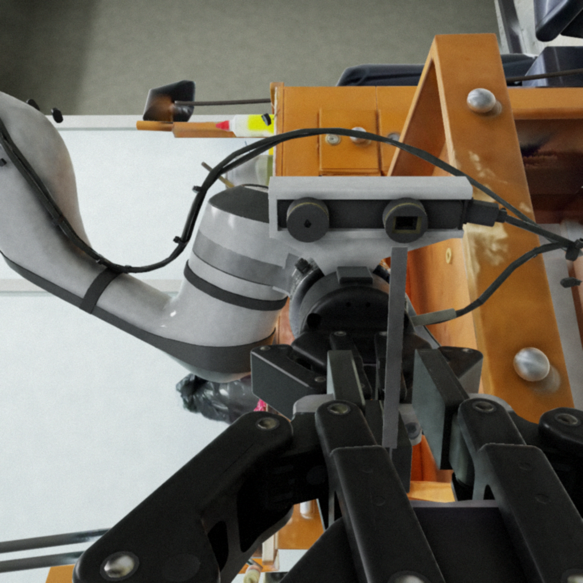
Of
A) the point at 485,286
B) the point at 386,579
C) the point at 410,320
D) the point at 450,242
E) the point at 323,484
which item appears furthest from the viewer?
the point at 450,242

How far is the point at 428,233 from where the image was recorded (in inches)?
13.36

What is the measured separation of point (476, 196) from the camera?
20.59 inches

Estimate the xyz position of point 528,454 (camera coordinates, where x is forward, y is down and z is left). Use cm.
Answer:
(10.4, 3.3, -4.9)

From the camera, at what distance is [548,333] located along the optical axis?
46.9cm

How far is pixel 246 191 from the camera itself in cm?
42.4

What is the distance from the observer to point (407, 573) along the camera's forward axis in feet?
0.253

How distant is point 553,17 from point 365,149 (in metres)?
0.550

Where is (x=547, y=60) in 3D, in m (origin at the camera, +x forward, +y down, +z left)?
(1.019, -0.465, -0.515)

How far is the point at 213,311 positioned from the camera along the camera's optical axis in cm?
43.0

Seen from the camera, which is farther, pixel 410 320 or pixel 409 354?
pixel 410 320

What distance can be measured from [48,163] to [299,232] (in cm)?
23.8

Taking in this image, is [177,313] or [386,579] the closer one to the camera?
[386,579]

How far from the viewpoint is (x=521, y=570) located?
85mm

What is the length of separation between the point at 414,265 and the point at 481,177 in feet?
1.431

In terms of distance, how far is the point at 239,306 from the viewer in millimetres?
428

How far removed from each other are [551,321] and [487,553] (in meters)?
0.438

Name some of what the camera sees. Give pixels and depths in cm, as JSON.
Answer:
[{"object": "dark grey thin strip", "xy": [393, 338], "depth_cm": 18.5}]
